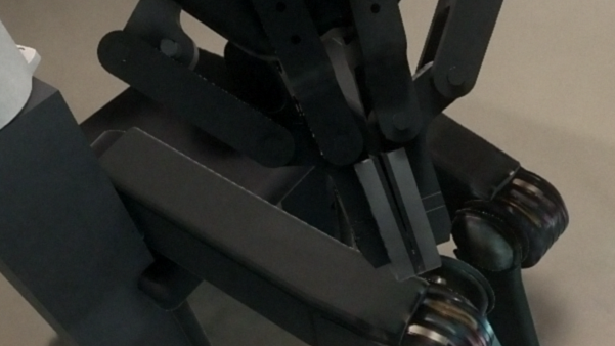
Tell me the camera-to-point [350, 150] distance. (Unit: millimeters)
161
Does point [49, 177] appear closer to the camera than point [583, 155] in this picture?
yes
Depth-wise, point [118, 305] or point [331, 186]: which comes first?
point [118, 305]
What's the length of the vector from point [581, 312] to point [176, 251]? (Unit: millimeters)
826
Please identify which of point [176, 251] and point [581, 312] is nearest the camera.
point [176, 251]
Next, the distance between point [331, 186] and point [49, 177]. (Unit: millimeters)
598
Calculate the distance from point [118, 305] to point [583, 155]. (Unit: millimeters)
1141
